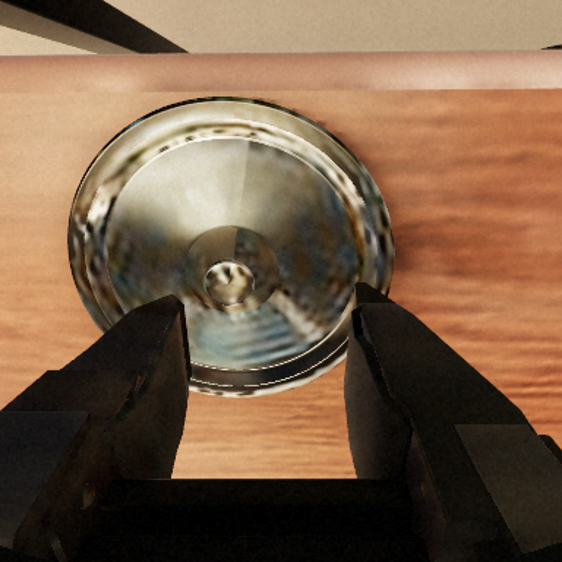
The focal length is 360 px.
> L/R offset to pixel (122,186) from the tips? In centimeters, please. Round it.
4 cm left to line up with pixel (122,186).
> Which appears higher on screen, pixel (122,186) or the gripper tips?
In the image, pixel (122,186) appears higher than the gripper tips.
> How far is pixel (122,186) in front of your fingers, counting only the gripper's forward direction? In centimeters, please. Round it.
Roughly 3 cm.
